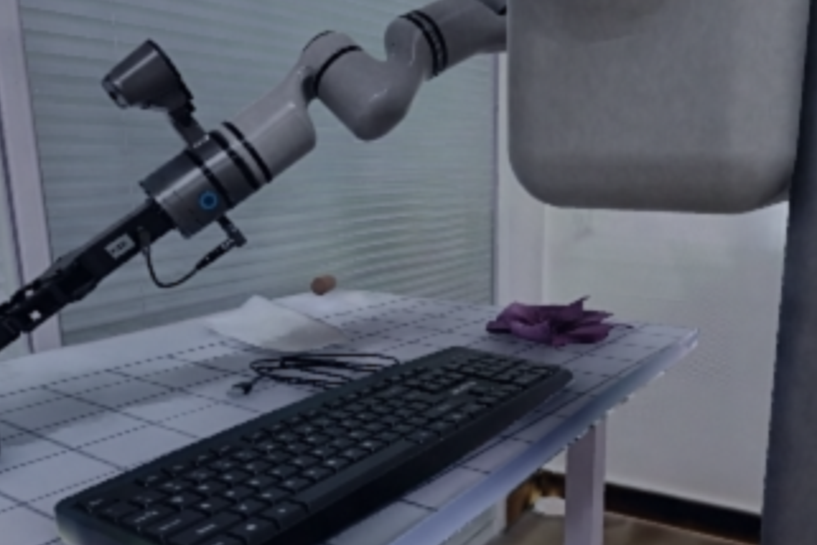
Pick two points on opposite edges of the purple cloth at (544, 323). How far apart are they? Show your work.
Physical size ~ 14.6 cm
Edge pixels: (486, 328), (602, 319)
Size in pixels = sqrt((602 - 486)**2 + (328 - 319)**2) = 116 px
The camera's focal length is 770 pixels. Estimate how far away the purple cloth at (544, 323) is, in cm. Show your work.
Distance = focal length * physical size / size in pixels = 770 * 14.6 / 116 = 96.9 cm
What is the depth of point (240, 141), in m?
0.605
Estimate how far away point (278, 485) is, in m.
0.491
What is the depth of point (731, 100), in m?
0.416
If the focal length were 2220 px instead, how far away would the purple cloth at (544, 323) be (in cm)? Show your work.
Distance = focal length * physical size / size in pixels = 2220 * 14.6 / 116 = 279.4 cm
